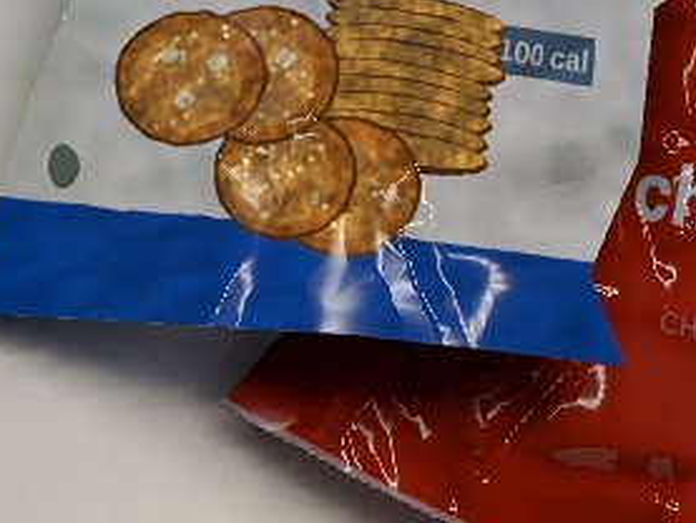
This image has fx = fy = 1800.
### How far away from the viewer does the point at (353,501) sit?
[A] 26.5 in
[B] 15.9 in
B

### camera to the point at (538,232) distance pls
[A] 14.5 in
[B] 9.9 in
A

### From the camera's point of view, is the point at (18,287) more than 20 in away?
[A] Yes
[B] No
B

### Check: the point at (657,31) nearer than 30 in to camera?
[A] No
[B] Yes
B

### Depth estimate for the point at (119,214), please.
[A] 4.7 in
[B] 10.2 in
[C] 7.0 in
[D] 15.0 in
D

